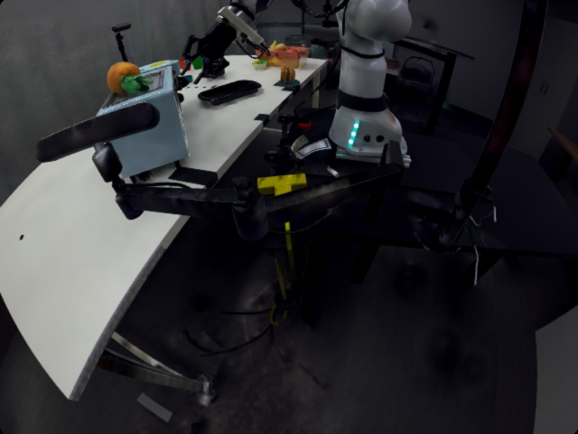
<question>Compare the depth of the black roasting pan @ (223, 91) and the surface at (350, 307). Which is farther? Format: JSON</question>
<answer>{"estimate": "surface at (350, 307)"}</answer>
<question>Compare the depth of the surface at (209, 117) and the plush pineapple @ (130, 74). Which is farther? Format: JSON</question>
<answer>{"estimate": "surface at (209, 117)"}</answer>
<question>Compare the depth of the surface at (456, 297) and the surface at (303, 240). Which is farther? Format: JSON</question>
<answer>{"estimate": "surface at (456, 297)"}</answer>
